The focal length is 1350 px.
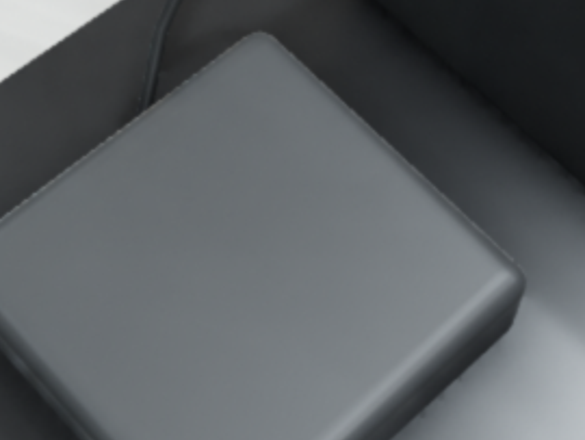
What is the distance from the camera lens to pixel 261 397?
34.5 centimetres

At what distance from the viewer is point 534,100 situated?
0.397 metres

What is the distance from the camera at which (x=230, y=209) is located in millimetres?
369

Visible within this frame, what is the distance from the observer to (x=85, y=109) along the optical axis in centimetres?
42.7

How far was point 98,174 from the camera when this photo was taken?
1.226ft

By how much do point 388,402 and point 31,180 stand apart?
0.138 m

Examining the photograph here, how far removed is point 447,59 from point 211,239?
107 mm

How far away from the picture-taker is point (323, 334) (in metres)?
0.353

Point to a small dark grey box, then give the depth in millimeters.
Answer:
(200,287), 359 millimeters

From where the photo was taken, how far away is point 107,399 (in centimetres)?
34.5

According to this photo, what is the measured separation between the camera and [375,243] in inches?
14.34

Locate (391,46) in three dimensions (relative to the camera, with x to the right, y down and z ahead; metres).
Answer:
(0.032, -0.056, 0.437)

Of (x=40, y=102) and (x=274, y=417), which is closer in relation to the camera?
(x=274, y=417)

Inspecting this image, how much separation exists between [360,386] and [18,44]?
3.789 feet

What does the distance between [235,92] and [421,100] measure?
0.233ft

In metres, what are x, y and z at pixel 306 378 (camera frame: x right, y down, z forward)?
(0.004, 0.040, 0.347)
